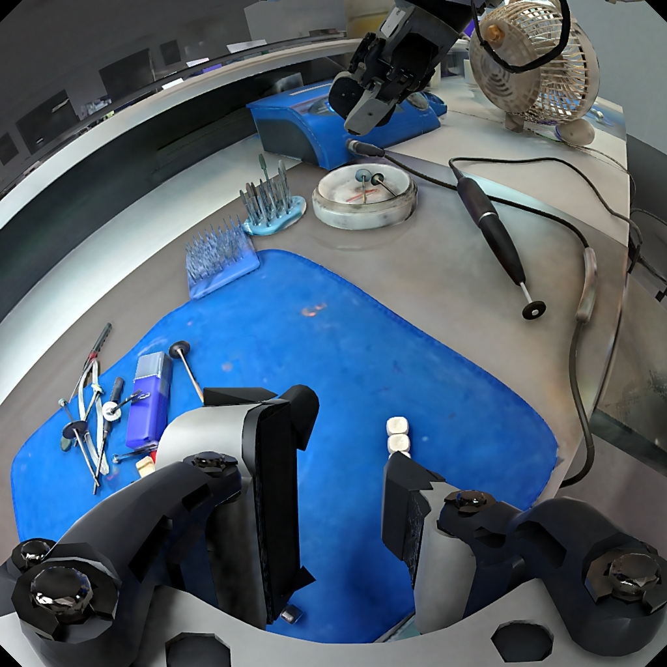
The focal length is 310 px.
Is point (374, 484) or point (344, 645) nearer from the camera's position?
point (344, 645)

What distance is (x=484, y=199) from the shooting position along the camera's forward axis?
213 millimetres

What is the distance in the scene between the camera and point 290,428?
73 millimetres

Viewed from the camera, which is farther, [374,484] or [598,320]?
[598,320]

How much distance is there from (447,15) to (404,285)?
19.7 centimetres

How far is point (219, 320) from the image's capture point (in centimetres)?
20.0

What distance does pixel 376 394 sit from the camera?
0.153 meters

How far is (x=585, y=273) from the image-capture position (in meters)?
0.182

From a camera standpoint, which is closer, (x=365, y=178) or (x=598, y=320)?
(x=598, y=320)

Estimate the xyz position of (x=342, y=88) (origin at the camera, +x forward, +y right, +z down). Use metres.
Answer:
(0.208, 0.007, -0.205)

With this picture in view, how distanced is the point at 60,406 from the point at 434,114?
22.05 inches

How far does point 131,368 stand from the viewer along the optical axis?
18.7 centimetres

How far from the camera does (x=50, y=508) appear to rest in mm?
127

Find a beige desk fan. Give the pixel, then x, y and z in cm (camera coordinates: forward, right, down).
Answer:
[501, 83], at (30.2, 24.1, -35.8)

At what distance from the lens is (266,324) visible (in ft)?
0.627

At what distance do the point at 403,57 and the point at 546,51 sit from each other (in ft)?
1.184

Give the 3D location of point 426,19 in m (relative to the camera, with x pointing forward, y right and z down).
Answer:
(0.121, 0.059, -0.198)

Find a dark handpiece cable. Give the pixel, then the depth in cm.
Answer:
(582, 313), 15.2 cm

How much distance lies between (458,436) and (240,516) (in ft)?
0.388
